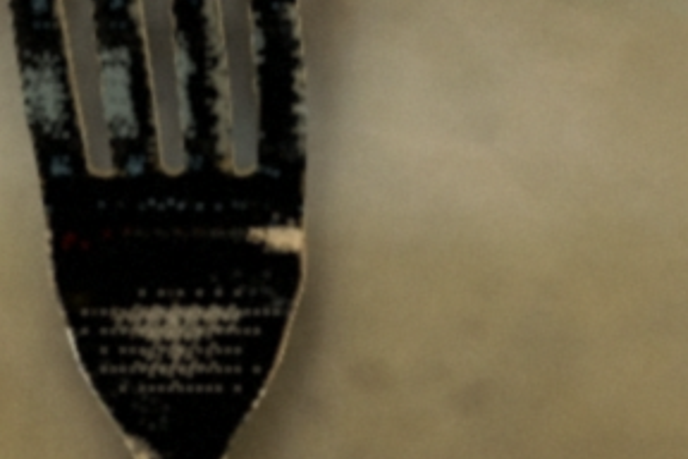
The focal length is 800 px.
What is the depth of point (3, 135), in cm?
7.6
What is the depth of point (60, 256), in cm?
7.8
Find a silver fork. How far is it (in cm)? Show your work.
Location: (151, 335)
Endpoints: (45, 241), (305, 212)
Apparent span = √((305 - 45)² + (241 - 212)²) = 262 px
True span ≈ 2.5 cm
Depth = focal length · true span / apparent span = 800 · 2.5 / 262 = 7.6 cm
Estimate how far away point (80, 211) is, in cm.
7.7
